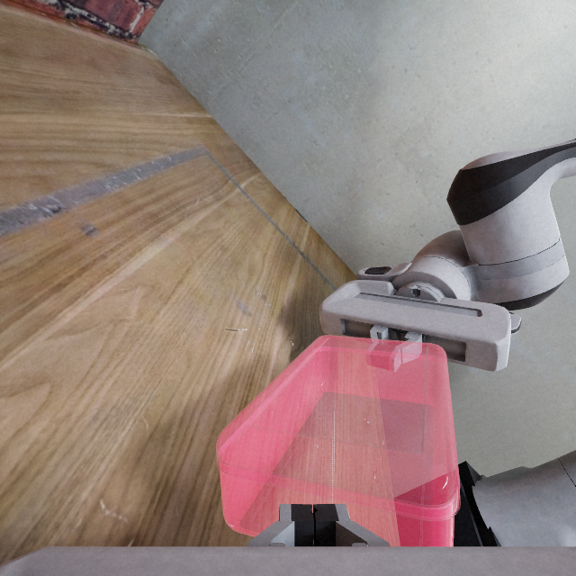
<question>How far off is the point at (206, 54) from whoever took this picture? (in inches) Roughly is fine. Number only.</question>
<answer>33</answer>
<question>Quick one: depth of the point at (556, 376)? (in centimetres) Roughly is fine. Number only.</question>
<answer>108</answer>
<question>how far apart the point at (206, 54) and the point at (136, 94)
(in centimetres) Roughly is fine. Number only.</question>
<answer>31</answer>
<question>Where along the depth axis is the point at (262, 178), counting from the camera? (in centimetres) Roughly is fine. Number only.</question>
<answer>89</answer>
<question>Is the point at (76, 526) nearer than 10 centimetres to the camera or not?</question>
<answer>No</answer>
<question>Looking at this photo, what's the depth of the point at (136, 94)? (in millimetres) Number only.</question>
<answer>617</answer>
